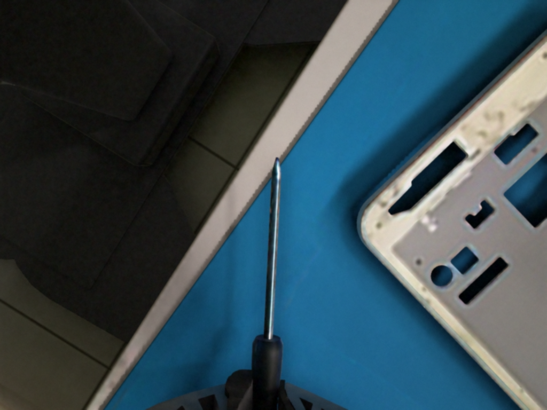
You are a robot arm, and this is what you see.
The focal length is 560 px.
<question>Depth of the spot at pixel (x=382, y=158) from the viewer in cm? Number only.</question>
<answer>12.9</answer>
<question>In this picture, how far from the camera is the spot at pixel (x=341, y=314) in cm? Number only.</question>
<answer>13.1</answer>
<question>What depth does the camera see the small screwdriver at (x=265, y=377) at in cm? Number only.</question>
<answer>10.9</answer>
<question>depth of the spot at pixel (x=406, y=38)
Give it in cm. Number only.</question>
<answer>12.7</answer>
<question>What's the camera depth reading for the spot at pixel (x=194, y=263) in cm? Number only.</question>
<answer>13.2</answer>
